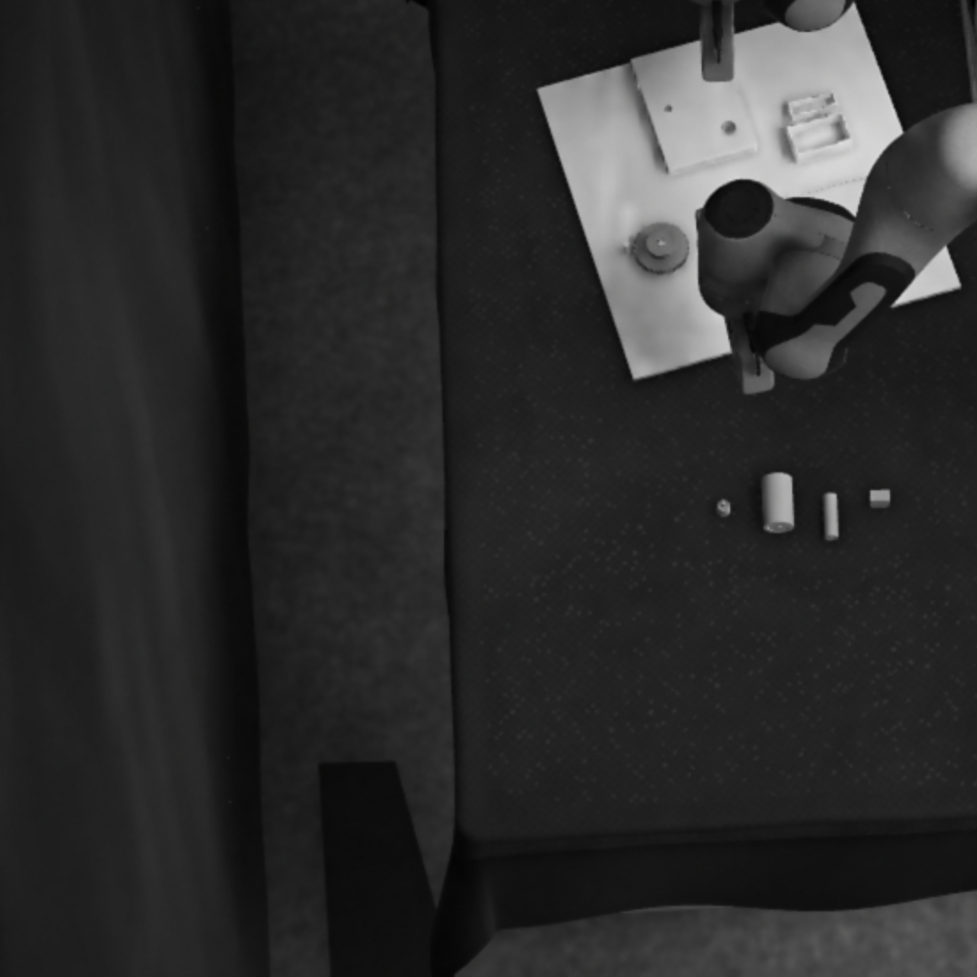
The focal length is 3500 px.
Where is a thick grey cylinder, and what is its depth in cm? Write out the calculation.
Location: (773, 496)
Opposite edges: (778, 472), (778, 532)
Size in the image = 532 - 472 = 60 px
Real size: about 6.5 cm
Depth = focal length * real size / size in the image = 3500 * 6.5 / 60 = 379.2 cm
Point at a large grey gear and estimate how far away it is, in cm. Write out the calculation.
Location: (643, 244)
Opposite edges: (632, 248), (688, 248)
Size in the image = 688 - 632 = 56 px
Real size: about 6.3 cm
Depth = focal length * real size / size in the image = 3500 * 6.3 / 56 = 393.8 cm
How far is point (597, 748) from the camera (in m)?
3.724
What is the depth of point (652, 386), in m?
3.887
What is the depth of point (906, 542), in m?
3.811
